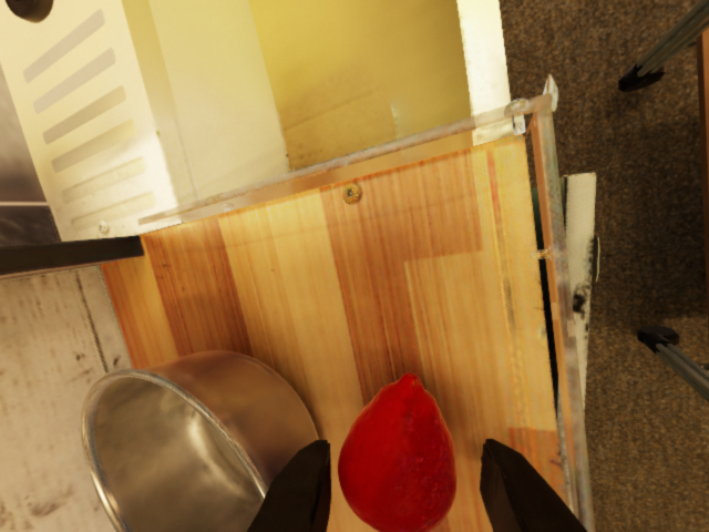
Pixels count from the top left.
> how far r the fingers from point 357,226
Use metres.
~0.089 metres
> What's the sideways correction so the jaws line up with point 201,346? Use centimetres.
left: 10.8 centimetres
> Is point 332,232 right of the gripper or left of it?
left
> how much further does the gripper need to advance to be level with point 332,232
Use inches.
~1.4 inches
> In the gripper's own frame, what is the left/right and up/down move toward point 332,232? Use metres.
left: 0.027 metres, up: 0.080 metres
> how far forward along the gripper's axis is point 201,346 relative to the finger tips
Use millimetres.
~66 millimetres
